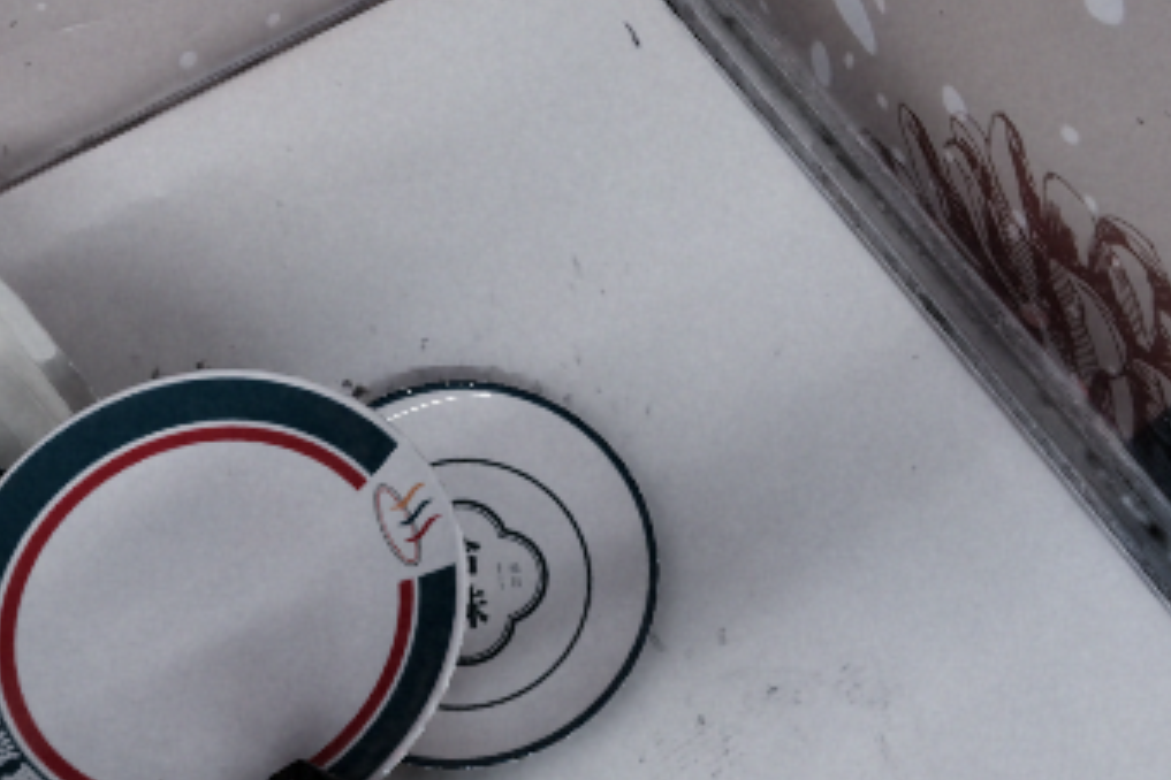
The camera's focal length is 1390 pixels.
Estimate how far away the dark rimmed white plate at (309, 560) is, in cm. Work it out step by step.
Actual size ≈ 15.2 cm
Opposite edges: (82, 411), (283, 769)
Size in the image = √((283 − 82)² + (769 − 411)²) = 411 px
Distance = focal length × actual size / size in the image = 1390 × 15.2 / 411 = 51.4 cm
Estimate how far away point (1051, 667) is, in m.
0.668
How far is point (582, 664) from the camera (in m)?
0.627
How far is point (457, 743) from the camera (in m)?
0.603
